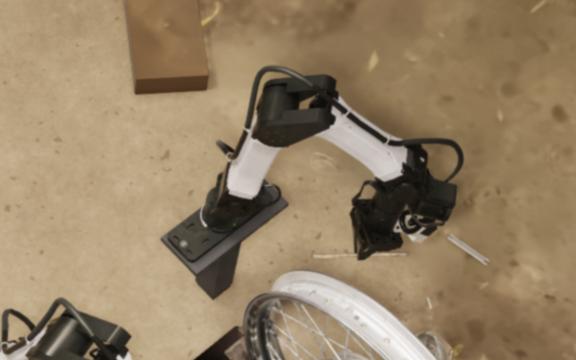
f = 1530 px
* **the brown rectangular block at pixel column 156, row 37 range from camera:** 3.17 metres
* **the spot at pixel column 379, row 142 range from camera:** 2.44 metres
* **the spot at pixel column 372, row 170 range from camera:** 2.48 metres
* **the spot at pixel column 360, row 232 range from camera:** 2.64 metres
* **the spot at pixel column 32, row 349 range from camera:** 2.20 metres
